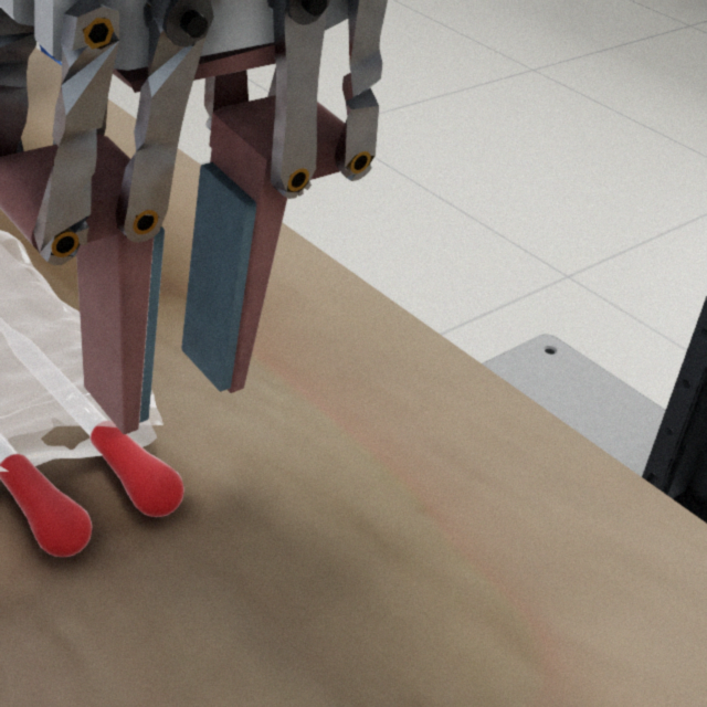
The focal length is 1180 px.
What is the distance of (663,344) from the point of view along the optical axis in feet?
5.847

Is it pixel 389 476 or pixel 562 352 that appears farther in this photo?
pixel 562 352

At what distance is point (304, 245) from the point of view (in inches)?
18.48

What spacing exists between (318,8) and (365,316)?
0.208 meters

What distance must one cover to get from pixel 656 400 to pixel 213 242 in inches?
57.34

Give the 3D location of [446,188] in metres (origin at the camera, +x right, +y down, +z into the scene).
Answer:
(0.166, -0.294, 2.101)

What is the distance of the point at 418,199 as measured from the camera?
205.5cm

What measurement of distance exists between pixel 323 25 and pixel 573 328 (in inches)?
62.26

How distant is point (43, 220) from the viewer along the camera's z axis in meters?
0.229

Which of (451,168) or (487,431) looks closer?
(487,431)

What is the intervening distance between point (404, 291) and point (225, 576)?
1.503 metres

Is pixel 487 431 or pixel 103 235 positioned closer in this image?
pixel 103 235

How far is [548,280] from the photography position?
1891 mm

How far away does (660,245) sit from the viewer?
6.643 feet

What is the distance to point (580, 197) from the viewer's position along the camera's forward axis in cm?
213.4

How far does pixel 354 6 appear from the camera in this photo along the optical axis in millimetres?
247

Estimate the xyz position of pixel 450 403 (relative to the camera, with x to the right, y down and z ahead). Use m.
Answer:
(0.033, 0.017, 0.399)
